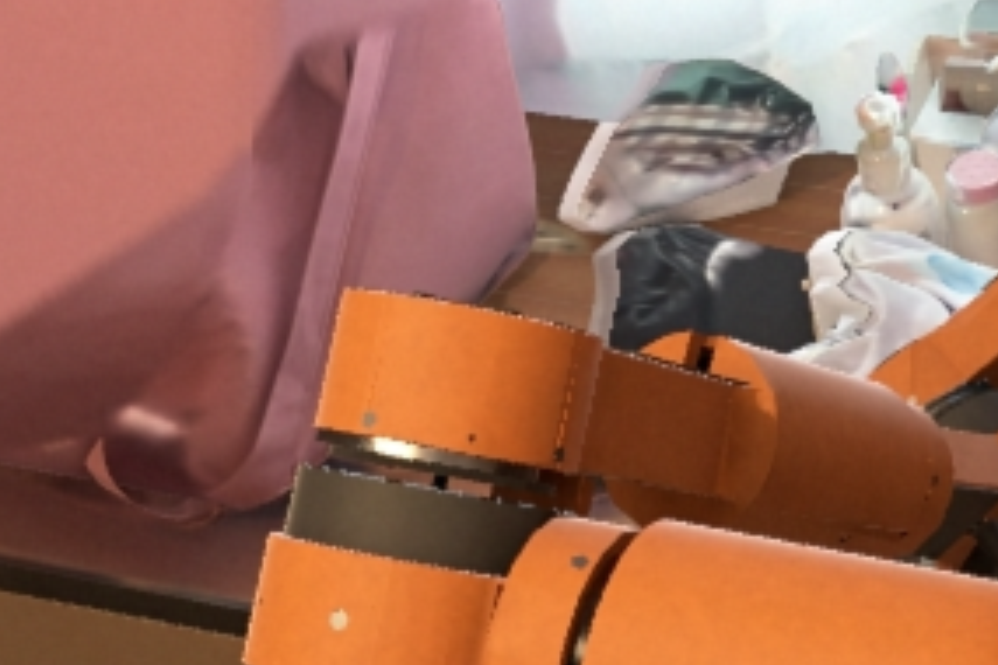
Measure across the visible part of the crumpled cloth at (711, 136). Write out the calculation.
Real span ≈ 14.7 cm
Edges: (581, 155), (818, 122)
Apparent span = √((818 - 581)² + (155 - 122)²) = 239 px
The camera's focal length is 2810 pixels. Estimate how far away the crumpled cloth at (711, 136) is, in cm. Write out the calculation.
Distance from the camera = focal length × real span / apparent span = 2810 × 14.7 / 239 = 172.8 cm
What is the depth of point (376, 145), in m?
1.523
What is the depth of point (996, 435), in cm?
109.0
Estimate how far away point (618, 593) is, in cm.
72.4
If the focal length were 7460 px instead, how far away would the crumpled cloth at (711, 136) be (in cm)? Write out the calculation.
Distance from the camera = focal length × real span / apparent span = 7460 × 14.7 / 239 = 458.8 cm
